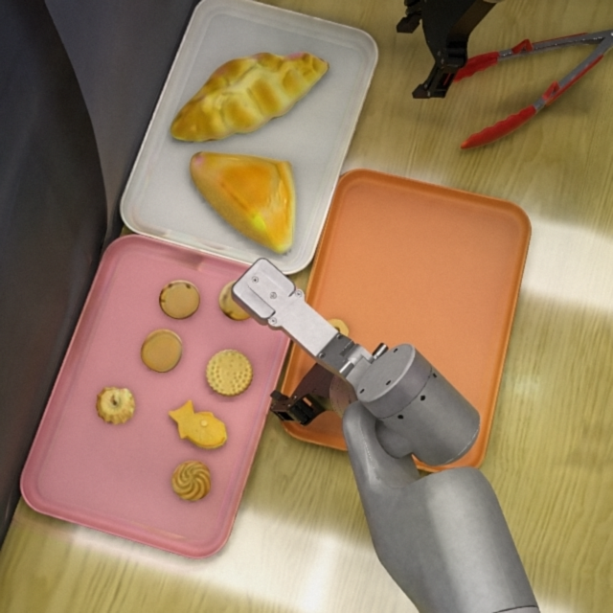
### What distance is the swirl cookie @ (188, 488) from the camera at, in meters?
Approx. 1.078 m

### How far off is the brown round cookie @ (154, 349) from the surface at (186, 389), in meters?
Approx. 0.053 m

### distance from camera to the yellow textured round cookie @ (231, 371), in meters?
Approx. 1.110 m

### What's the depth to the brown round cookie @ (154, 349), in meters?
Approx. 1.122 m

